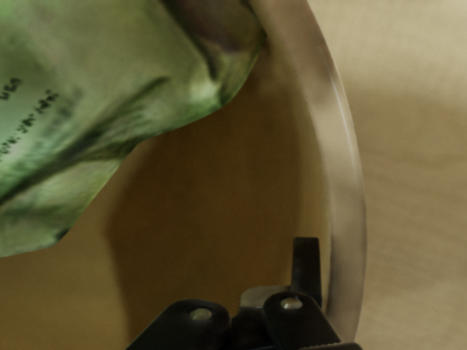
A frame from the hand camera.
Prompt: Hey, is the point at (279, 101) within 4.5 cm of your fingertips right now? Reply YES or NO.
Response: NO.

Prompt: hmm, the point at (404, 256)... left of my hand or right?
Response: Hmm, right.

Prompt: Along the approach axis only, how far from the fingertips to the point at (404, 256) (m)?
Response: 0.108 m more.

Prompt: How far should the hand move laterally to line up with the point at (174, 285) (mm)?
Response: 90 mm to the left.

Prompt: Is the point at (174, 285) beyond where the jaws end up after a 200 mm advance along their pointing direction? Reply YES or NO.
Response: NO.

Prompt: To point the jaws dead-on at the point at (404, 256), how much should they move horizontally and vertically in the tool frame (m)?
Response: It's 0.023 m to the right and 0.047 m down in the gripper's frame.

